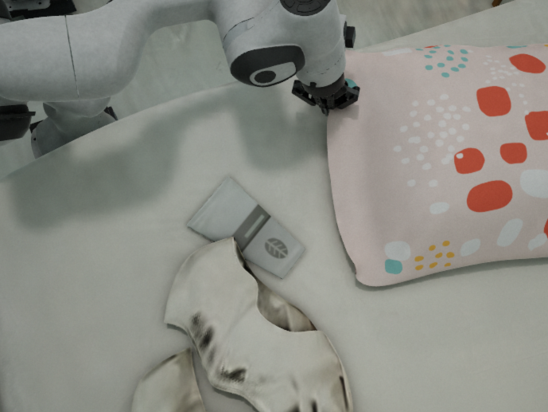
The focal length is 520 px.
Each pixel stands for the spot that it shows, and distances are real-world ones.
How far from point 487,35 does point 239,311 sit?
0.803 metres

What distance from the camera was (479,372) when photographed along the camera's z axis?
0.960m

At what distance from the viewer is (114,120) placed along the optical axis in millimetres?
1380

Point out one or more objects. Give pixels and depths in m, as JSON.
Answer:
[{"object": "beige crumpled cloth", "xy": [274, 339], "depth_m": 0.904}, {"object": "grey printed packet", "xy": [223, 217], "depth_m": 0.990}]

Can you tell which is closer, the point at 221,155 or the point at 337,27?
the point at 337,27

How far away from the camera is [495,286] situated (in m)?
1.002

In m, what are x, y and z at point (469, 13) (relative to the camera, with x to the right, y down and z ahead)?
(0.628, -0.618, 1.659)

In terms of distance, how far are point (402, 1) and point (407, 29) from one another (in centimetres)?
10.0

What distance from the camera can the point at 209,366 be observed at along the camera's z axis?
89.7 cm

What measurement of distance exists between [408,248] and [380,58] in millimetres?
362

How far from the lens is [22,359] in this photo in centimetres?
95.0

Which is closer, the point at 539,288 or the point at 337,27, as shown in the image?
the point at 337,27

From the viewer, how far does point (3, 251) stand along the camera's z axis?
991mm

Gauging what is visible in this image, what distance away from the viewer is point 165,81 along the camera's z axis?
5.005 feet

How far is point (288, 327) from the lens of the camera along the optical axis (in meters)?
0.935

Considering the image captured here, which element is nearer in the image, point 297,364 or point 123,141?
point 297,364

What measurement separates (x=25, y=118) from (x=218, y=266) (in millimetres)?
391

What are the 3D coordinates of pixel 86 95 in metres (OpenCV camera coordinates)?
(-0.249, -0.147, 0.697)
